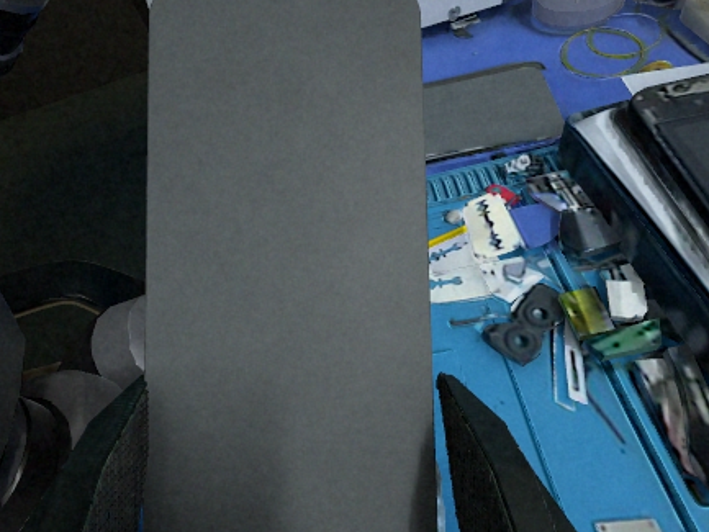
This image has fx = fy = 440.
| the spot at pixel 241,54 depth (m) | 0.108 |
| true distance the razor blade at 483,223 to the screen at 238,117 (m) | 0.171 |
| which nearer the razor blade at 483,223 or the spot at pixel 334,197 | spot at pixel 334,197 |
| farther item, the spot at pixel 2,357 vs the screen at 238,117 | spot at pixel 2,357 |
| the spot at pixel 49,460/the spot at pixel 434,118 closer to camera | spot at pixel 49,460 |
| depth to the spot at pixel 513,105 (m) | 0.295 |
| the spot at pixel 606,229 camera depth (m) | 0.224 |
